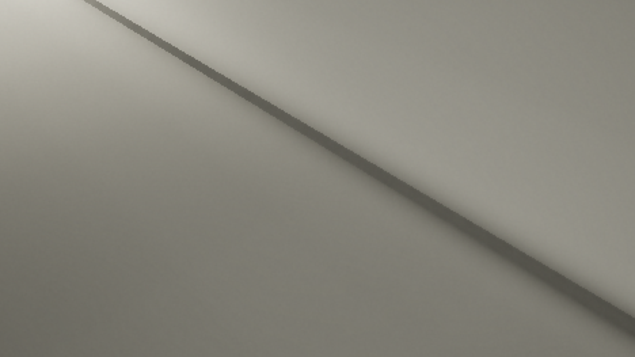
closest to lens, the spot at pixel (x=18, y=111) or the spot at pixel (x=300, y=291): the spot at pixel (x=300, y=291)
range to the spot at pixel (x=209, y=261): 0.099 meters
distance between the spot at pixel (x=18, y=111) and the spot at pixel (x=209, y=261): 0.085 meters
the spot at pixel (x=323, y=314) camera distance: 0.090 meters
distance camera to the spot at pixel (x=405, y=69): 0.103 meters
